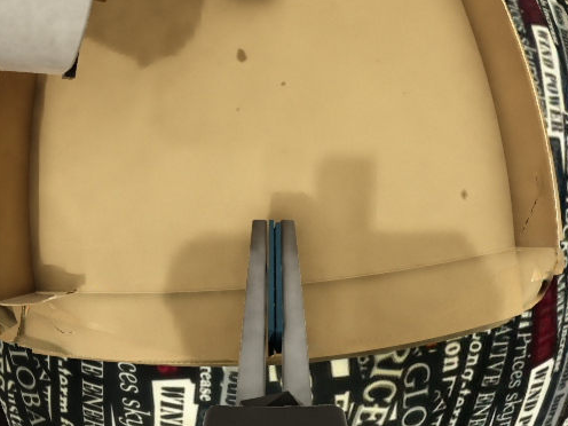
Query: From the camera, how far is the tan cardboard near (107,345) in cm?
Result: 16.2
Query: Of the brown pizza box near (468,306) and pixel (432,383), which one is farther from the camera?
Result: pixel (432,383)
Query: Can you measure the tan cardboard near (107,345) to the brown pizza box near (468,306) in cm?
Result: 21.0
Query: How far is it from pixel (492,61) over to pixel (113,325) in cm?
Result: 28.3
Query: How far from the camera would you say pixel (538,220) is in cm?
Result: 15.4
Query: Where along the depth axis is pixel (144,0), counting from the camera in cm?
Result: 17.4
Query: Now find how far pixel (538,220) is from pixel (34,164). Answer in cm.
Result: 30.5
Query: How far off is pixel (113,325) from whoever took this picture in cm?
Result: 16.6
